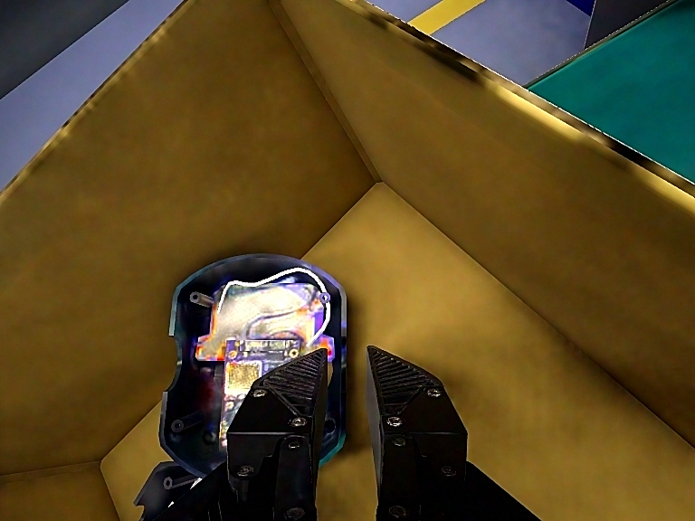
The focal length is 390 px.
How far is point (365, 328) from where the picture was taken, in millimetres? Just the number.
232

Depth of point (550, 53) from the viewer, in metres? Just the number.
1.099

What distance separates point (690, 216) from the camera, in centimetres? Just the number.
7.0

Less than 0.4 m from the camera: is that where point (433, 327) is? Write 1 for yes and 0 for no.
1

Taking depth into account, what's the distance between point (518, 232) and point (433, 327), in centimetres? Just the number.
9.4

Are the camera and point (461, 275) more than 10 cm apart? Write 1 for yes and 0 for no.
1

